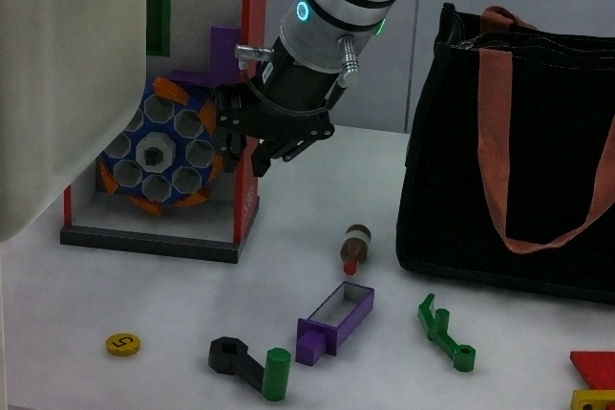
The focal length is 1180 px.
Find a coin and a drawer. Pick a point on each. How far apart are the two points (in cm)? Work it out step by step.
Coin: at (117, 345), depth: about 83.1 cm
Drawer: at (321, 329), depth: about 83.6 cm
Difference in the image plane: about 14.3 cm
Depth difference = 83.6 - 83.1 = 0.5 cm
Distance = sqrt(difference in the image plane^2 + depth difference^2) = sqrt(14.3^2 + 0.5^2) = 14.3 cm
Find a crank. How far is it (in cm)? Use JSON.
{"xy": [239, 362], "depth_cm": 80.2}
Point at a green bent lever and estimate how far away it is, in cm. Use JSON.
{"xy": [457, 355], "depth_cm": 82.2}
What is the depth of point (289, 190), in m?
1.11
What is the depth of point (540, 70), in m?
0.91
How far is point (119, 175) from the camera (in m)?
1.01
